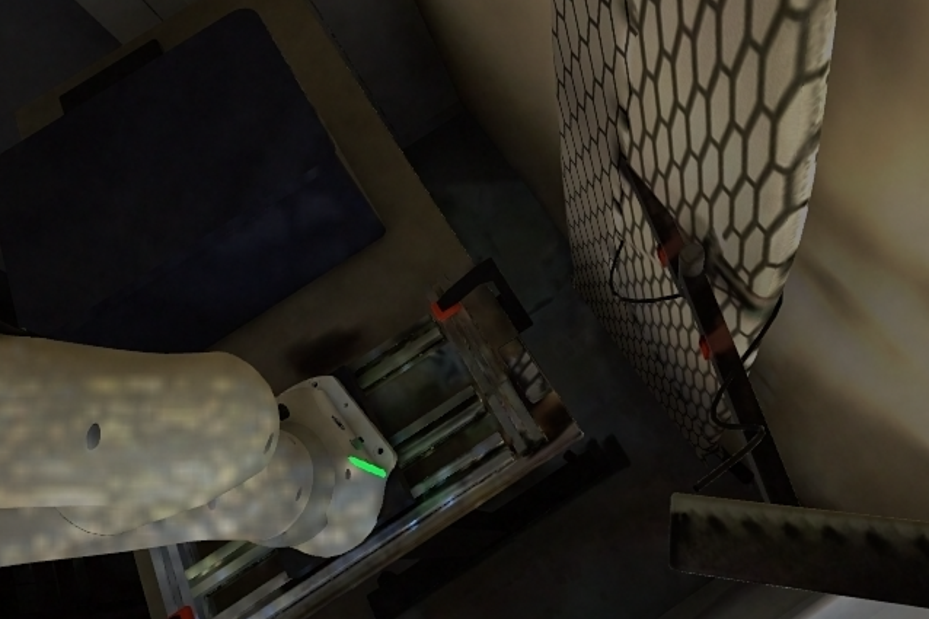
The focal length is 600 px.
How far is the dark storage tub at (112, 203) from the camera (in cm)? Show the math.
Real size ≈ 44.3 cm
Edges: (14, 305), (321, 117)
Apparent size = √((321 − 14)² + (305 − 117)²) = 360 px
Distance from the camera = focal length × real size ÷ apparent size = 600 × 44.3 ÷ 360 = 73.8 cm
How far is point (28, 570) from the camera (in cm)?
159.0
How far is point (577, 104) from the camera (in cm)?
62.0
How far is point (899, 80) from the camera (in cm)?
33.9
